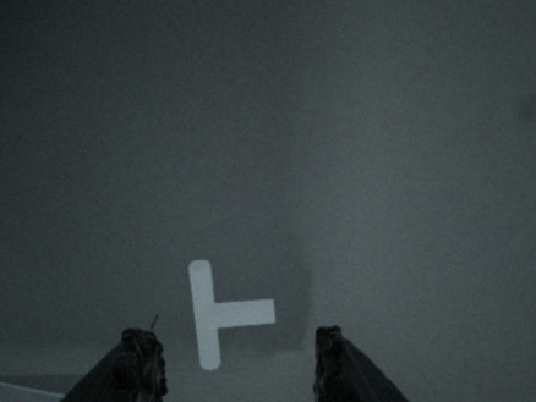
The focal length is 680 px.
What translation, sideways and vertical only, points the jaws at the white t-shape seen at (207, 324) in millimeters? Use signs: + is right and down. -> -4, -3
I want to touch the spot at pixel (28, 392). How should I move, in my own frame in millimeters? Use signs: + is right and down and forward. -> -33, 10, 6
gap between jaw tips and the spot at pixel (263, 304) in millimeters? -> 10
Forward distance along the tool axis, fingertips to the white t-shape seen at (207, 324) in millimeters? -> 6
